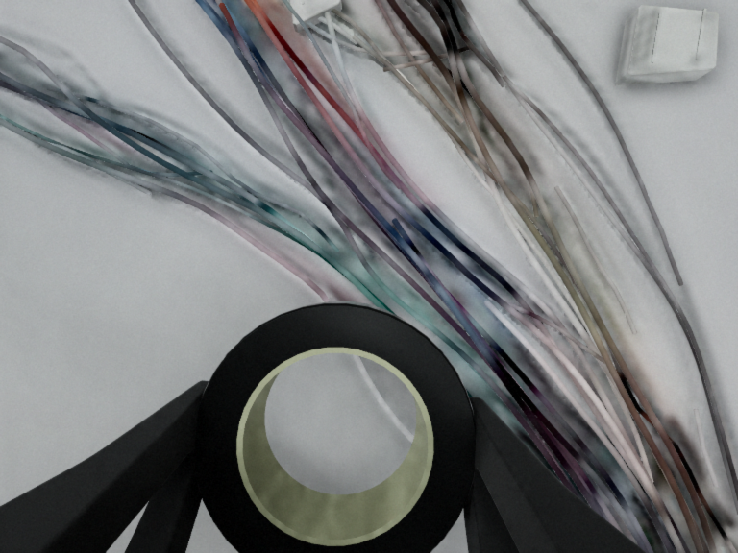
| the small white connector at (667, 51) target offset from the fingertips | 9.6cm right, 6.8cm up and 8.5cm forward |
